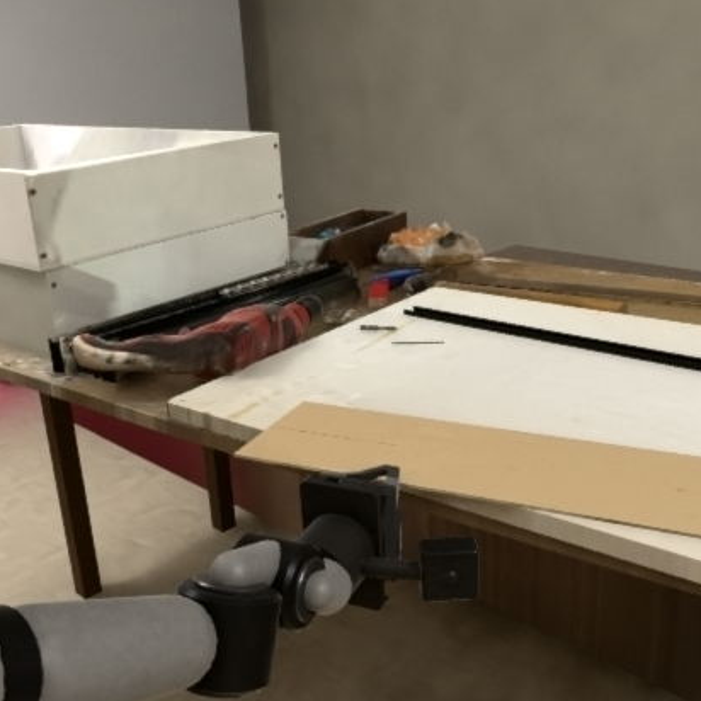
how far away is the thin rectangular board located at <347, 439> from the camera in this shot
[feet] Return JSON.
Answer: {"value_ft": 2.8}
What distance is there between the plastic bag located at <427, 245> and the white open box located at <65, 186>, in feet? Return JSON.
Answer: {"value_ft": 2.1}
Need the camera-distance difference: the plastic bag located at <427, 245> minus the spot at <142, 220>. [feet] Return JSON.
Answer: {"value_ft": 1.0}
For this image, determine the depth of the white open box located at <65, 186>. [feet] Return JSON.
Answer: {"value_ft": 3.8}
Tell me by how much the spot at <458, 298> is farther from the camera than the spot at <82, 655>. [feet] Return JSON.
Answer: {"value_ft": 2.9}
